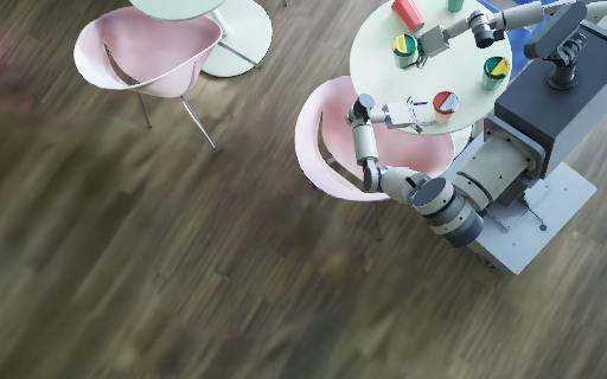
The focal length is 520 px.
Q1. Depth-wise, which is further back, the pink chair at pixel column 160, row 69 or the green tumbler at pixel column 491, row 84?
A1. The pink chair

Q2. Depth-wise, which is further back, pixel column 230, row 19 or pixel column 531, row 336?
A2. Pixel column 230, row 19

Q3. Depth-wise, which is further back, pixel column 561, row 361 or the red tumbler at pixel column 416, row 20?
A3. Pixel column 561, row 361

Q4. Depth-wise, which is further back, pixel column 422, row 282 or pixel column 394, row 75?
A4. Pixel column 422, row 282

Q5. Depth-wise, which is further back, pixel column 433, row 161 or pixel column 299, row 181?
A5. Pixel column 299, row 181

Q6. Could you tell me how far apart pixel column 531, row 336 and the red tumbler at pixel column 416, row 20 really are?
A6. 1.47 m

